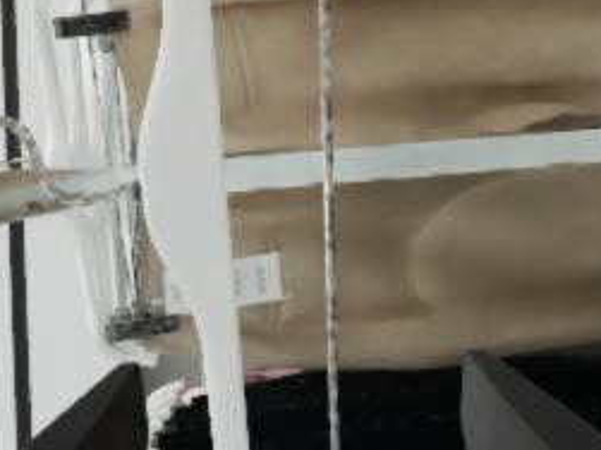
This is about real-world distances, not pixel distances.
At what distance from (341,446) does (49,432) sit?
0.605 m

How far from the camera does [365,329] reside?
694mm

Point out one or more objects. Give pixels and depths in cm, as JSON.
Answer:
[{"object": "white clip hanger", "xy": [183, 89], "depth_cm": 20.1}]

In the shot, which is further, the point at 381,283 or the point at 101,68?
the point at 101,68

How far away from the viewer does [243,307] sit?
0.667m

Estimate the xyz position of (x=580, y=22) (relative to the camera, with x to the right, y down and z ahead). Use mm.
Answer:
(237, -173, 606)

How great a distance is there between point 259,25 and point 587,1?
27.4 centimetres

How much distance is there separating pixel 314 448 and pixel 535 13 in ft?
1.372

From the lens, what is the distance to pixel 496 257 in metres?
0.667

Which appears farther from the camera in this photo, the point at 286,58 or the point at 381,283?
the point at 381,283

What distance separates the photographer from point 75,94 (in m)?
0.663

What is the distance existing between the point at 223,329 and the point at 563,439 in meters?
0.172

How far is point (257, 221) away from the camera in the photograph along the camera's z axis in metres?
0.640

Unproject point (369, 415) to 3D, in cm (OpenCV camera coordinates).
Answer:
(6.8, 18.7, 77.0)

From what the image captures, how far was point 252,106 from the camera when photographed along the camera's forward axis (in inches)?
23.97

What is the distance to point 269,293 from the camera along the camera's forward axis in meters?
0.645

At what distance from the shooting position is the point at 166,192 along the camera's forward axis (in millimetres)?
217
